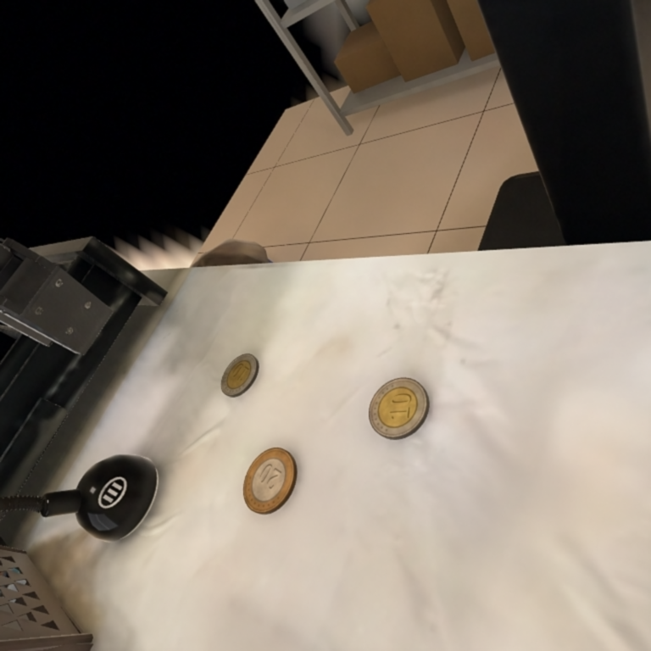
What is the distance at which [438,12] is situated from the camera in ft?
5.235

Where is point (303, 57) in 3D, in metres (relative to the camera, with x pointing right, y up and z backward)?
(-0.090, 1.074, -1.886)

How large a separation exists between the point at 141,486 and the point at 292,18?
1.945m

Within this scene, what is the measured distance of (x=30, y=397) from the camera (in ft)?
1.000

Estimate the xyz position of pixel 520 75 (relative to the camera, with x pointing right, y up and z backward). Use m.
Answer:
(0.252, 0.323, -0.608)

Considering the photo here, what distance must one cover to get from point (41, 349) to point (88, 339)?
0.340ft

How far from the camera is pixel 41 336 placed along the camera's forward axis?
0.849 feet

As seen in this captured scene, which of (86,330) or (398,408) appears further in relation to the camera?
(86,330)

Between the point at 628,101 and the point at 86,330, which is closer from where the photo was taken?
the point at 86,330

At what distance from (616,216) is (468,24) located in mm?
1162

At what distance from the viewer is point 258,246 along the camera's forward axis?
1.570 feet

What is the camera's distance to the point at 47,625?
0.804 ft

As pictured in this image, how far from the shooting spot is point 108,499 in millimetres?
233

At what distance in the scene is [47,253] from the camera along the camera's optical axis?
36.6 centimetres

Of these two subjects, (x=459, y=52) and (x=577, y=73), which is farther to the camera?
(x=459, y=52)

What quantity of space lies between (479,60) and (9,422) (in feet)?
5.982

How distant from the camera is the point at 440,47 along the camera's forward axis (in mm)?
1682
